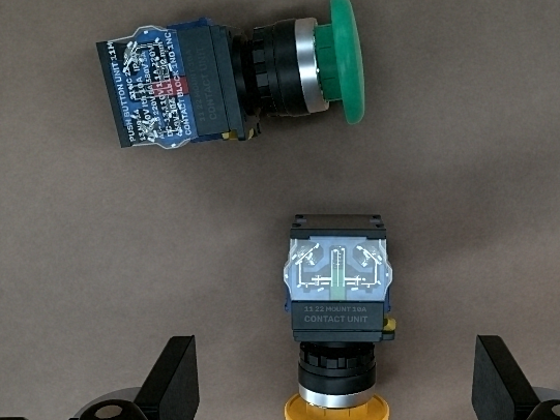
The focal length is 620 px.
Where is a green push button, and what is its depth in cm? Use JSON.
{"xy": [168, 100], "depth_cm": 19.2}
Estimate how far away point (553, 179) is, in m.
0.23
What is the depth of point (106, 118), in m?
0.22
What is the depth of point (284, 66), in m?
0.19
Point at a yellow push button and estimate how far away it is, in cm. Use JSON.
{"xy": [351, 265], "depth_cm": 20.9}
